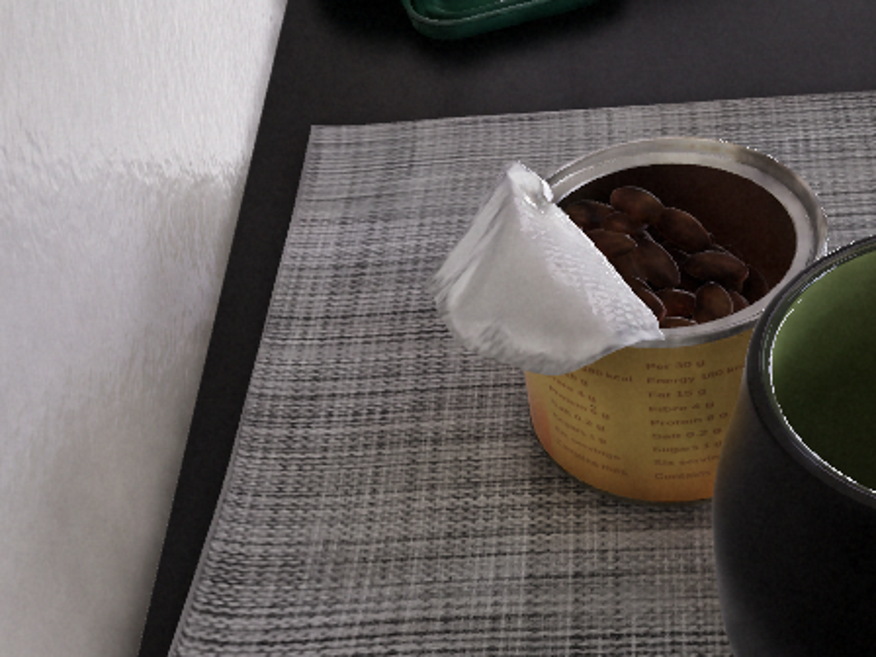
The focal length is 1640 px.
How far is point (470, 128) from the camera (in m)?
0.587
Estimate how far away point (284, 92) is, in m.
0.623
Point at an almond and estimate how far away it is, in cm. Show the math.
Location: (720, 270)
Edges: (684, 267), (746, 267)
Size in the image = 746 - 684 = 62 px
Physical size ~ 1.7 cm
Distance from the camera = focal length * physical size / size in the image = 1640 * 1.7 / 62 = 45.0 cm
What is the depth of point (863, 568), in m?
0.307
